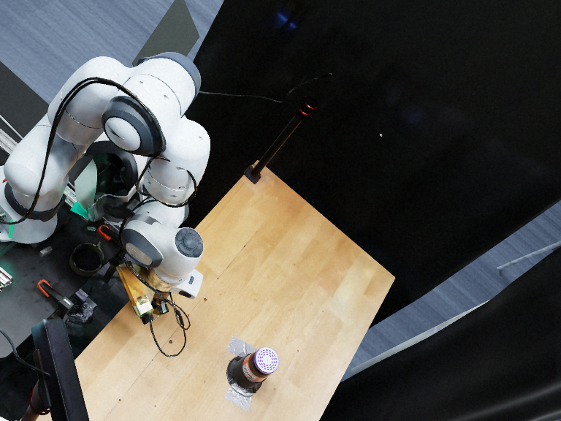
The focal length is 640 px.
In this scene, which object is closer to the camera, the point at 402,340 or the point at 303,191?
the point at 303,191

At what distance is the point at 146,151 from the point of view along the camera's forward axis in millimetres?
1096

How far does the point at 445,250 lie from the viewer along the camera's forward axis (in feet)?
6.668

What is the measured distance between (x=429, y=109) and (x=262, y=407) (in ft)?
2.948

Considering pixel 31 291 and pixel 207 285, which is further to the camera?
pixel 207 285

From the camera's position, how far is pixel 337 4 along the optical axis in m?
1.643

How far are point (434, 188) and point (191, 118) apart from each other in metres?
0.823

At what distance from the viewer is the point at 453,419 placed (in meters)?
1.658

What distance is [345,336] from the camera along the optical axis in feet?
6.226

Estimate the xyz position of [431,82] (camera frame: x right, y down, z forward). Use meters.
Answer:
(0.389, -0.331, 1.658)

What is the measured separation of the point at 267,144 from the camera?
6.793 ft

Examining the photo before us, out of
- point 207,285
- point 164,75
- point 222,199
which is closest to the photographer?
point 164,75

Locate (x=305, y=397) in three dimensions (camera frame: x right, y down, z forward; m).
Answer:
(0.068, 0.506, 1.741)

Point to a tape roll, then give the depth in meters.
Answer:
(71, 262), 1.627 meters

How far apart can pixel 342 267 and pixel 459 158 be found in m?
0.508

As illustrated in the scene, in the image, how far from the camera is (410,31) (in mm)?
1602

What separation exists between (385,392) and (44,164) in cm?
151.2

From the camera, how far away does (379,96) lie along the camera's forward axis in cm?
176.5
